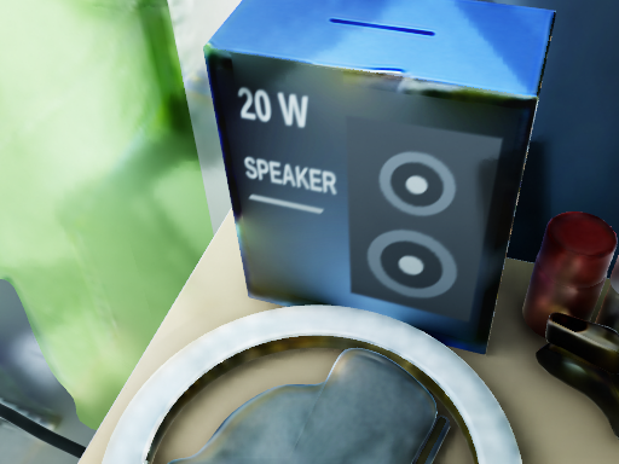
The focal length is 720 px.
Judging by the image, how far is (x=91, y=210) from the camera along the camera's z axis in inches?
32.14

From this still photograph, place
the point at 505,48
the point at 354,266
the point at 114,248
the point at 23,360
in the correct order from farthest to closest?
the point at 23,360 > the point at 114,248 > the point at 354,266 > the point at 505,48

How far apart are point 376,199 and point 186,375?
0.561 ft

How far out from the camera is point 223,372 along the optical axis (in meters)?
0.500

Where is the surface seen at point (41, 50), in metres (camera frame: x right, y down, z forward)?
(-0.250, -0.170, 0.672)

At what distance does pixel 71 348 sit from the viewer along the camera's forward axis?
3.360 ft

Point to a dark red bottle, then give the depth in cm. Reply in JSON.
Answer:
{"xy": [579, 256], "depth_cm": 45.5}

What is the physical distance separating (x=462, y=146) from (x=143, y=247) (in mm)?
536

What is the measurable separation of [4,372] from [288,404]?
3.751ft

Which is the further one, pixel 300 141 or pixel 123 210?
pixel 123 210

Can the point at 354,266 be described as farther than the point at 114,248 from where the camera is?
No

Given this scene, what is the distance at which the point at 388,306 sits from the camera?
19.92 inches

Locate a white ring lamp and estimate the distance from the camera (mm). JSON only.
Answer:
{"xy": [155, 402], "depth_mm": 461}

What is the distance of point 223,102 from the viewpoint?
1.403 ft

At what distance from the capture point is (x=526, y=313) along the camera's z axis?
1.709 feet

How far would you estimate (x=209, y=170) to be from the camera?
2.400ft

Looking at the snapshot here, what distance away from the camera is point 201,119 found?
2.253ft

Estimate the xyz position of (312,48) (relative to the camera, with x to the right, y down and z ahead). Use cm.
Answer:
(0.2, -10.2, 40.0)

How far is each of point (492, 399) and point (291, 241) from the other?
166 millimetres
